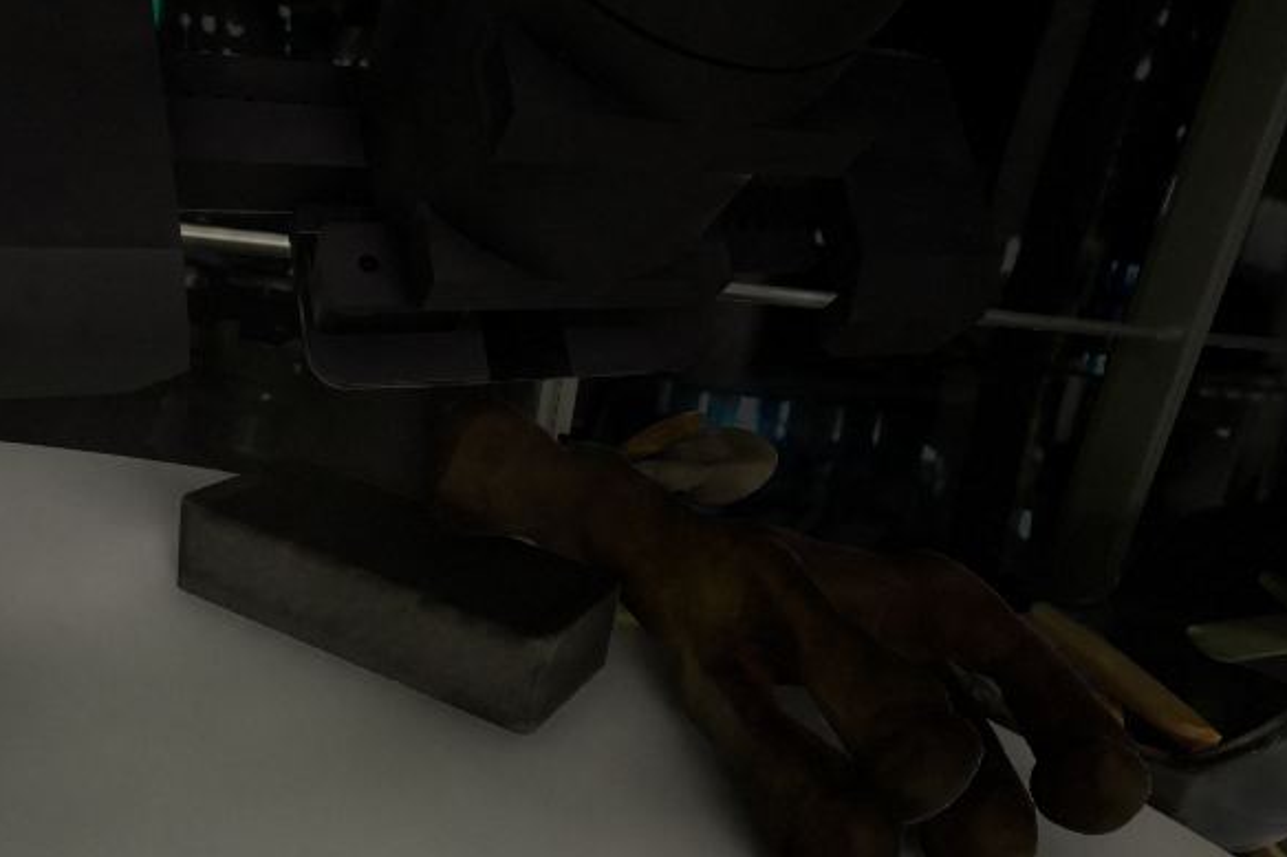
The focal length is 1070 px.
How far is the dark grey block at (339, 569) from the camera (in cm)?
31.2
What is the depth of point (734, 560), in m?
0.297
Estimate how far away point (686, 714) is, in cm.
30.9
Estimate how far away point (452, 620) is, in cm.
28.8
